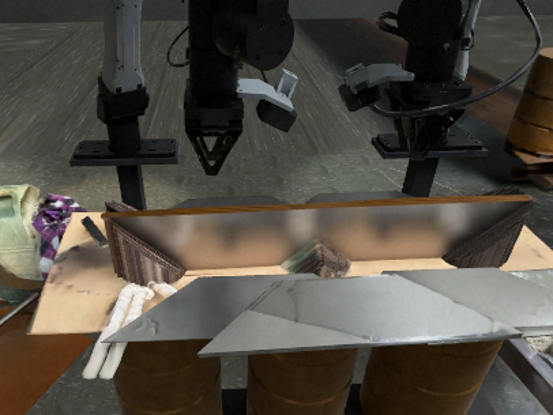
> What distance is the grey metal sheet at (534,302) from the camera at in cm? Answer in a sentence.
From the viewpoint of this photo, the grey metal sheet at (534,302) is 50.1 centimetres away.
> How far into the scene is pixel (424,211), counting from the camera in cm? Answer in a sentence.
The z-distance from the camera to pixel (424,211) is 57.4 centimetres.
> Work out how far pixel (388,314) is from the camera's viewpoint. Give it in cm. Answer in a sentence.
Pixel (388,314) lies at roughly 46.5 centimetres from the camera.
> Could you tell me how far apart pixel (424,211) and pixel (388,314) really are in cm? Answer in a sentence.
The actual distance between pixel (424,211) and pixel (388,314) is close to 16.8 centimetres.
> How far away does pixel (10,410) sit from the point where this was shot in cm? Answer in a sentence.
The distance between the lens and pixel (10,410) is 87.5 centimetres.
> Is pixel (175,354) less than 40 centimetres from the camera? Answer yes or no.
no
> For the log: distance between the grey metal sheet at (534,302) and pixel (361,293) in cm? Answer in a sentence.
The segment joining the grey metal sheet at (534,302) and pixel (361,293) has a length of 18.5 centimetres.
